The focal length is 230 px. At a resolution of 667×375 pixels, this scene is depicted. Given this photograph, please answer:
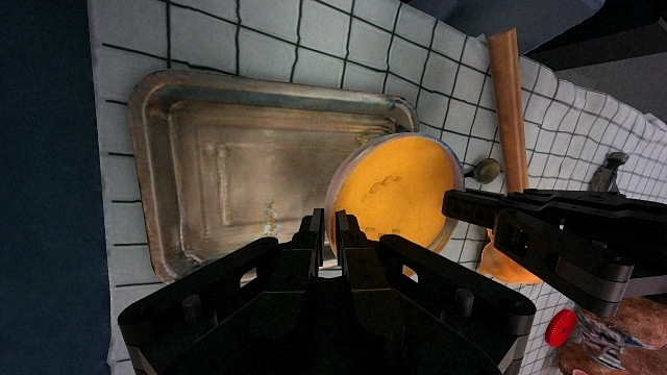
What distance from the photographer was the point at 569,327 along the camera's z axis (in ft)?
1.761

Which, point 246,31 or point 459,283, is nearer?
point 459,283

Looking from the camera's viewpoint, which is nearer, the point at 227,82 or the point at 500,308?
the point at 500,308

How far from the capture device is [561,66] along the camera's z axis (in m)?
0.600

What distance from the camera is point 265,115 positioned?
20.4 cm

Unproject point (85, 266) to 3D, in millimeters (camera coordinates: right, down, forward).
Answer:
(-200, 64, 186)

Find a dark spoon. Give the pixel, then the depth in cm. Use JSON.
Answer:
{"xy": [479, 174], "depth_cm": 32.1}

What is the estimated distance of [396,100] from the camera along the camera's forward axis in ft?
0.754

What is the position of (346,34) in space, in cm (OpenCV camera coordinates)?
(1.2, -14.2, 21.4)

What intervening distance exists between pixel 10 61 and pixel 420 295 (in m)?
0.276

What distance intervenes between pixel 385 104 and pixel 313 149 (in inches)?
3.30

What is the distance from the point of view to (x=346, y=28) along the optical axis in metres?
0.212

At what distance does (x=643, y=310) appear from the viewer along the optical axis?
1.536 ft

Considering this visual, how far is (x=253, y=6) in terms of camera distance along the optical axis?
18.3cm

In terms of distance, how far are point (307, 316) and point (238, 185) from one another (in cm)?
16.7

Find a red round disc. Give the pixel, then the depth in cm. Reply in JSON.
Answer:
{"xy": [563, 331], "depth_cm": 53.4}

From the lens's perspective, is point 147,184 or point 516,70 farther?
point 516,70

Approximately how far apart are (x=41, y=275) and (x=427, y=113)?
0.379 metres

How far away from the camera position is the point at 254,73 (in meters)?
0.195

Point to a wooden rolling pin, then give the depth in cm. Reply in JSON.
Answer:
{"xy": [496, 47], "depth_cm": 26.2}
